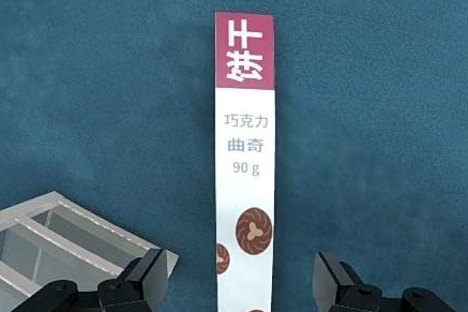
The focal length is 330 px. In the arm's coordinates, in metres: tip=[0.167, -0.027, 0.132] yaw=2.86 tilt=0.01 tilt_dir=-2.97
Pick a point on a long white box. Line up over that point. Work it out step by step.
Long white box: pixel (238, 89)
Where the gripper would land: (241, 219)
Gap right in the image ≈ -0.003 m
Gap up in the image ≈ 0.091 m
Image right, in the arm's axes = (cos(yaw), sin(yaw)) = (cos(2.86), sin(2.86)) = (-0.961, 0.278)
Image up, in the arm's axes = (-sin(yaw), cos(yaw)) = (-0.278, -0.961)
Move = gap right × image right + gap up × image up = -0.003 × (-0.961, 0.278) + 0.091 × (-0.278, -0.961) = (-0.022, -0.088) m
Goal = tip + move = (0.167, -0.027) + (-0.022, -0.088) = (0.145, -0.115) m
Length of the move = √((-0.022)² + (-0.088)²) = 0.091 m
Lined up to begin with (within 0.02 m)? 0.091 ≥ 0.02, so no
